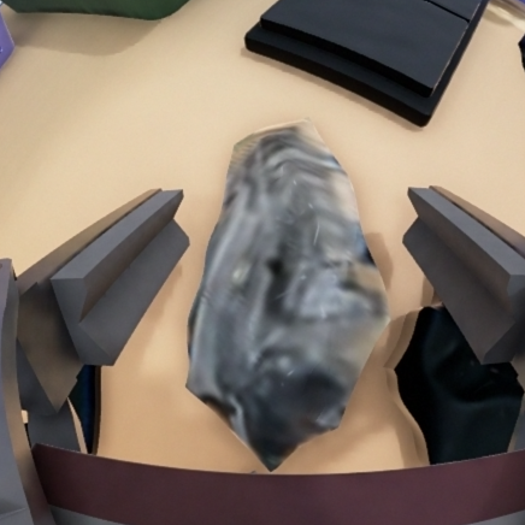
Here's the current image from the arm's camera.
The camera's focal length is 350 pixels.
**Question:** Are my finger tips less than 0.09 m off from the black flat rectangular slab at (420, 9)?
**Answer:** No

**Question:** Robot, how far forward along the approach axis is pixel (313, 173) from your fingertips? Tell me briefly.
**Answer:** 0.011 m along the approach axis.

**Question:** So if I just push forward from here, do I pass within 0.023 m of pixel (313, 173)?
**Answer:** Yes

